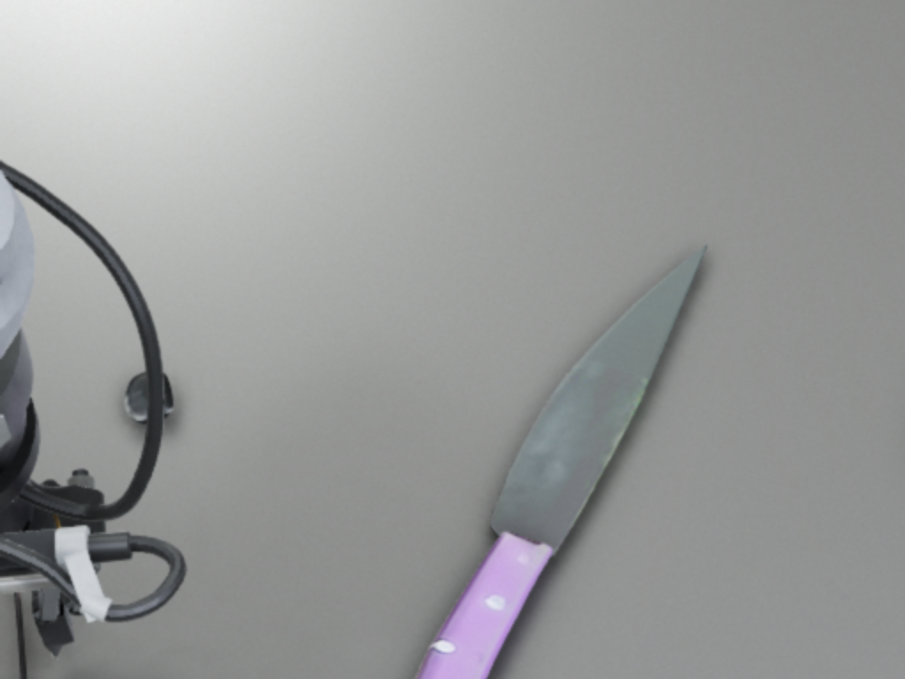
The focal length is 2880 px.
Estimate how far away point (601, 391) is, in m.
1.22
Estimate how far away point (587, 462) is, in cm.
119.8
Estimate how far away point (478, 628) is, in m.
1.15
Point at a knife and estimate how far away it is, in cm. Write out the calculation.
Pixel: (525, 524)
Edges: (503, 486), (574, 524)
Apparent size = √((574 - 503)² + (524 - 486)²) = 81 px
True size ≈ 3.4 cm
Depth = focal length × true size / apparent size = 2880 × 3.4 / 81 = 120.9 cm
